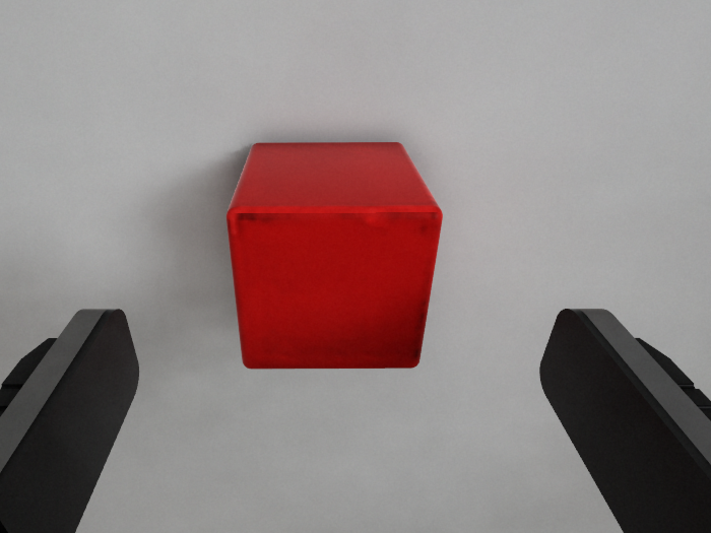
<question>gripper aperture needed for the red block? (Unit: cm) Leave out the unit.</question>
<answer>4.5</answer>
<question>From the camera, how far is the red block? (Unit: cm) Leave out the unit.</question>
<answer>9.6</answer>
